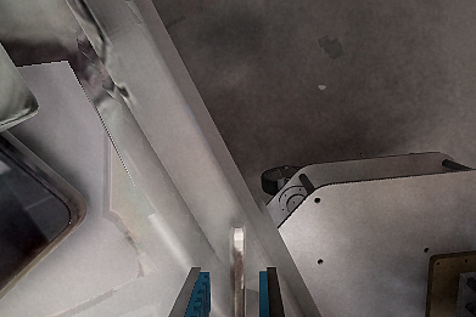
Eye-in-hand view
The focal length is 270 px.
am I lined up on the point at [130, 290] to within 2 cm
Format: JSON
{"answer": false}
image from the wrist: is it up or down to get on the point at [143, 173]
Format: JSON
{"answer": "up"}
Lateral offset, tool tip to the point at [143, 173]? (in cm) Format: JSON Use signs: + is right.
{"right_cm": -3.5}
depth of the point at [130, 290]
(in cm) Format: JSON
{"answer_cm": 11.9}
